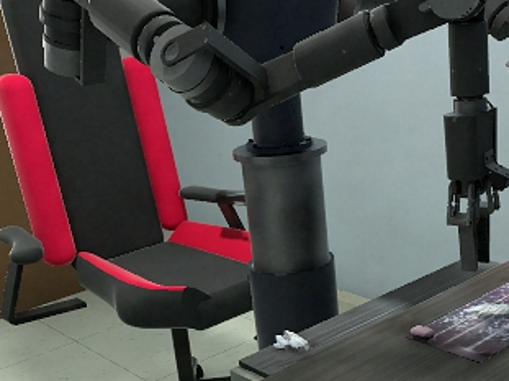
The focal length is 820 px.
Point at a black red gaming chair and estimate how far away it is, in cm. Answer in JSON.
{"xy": [120, 211], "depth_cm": 266.2}
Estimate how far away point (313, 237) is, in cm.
162.4
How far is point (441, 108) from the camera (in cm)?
266.8
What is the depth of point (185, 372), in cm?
257.8
